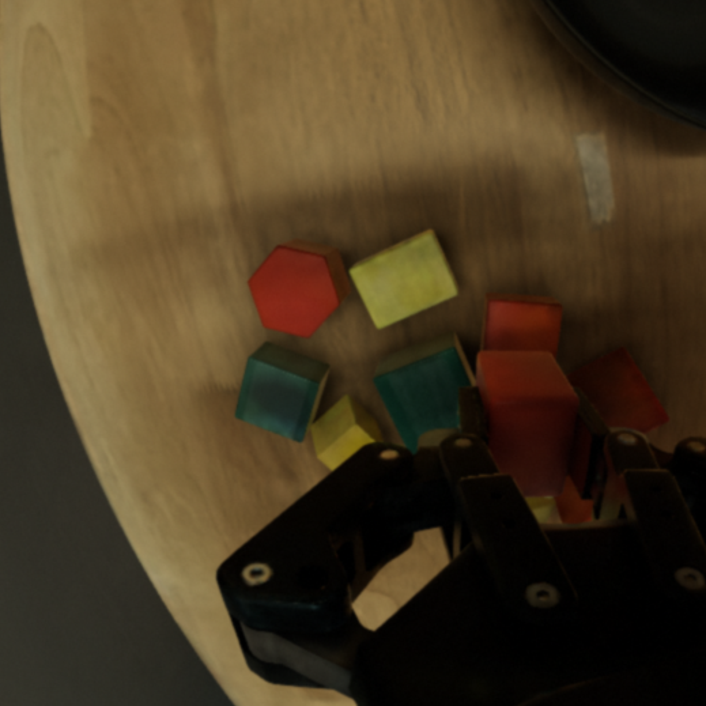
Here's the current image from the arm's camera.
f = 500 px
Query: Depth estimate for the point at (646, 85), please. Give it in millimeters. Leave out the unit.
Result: 163
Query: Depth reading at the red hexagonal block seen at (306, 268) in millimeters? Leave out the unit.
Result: 198
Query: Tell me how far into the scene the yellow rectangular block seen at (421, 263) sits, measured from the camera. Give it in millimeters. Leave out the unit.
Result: 199
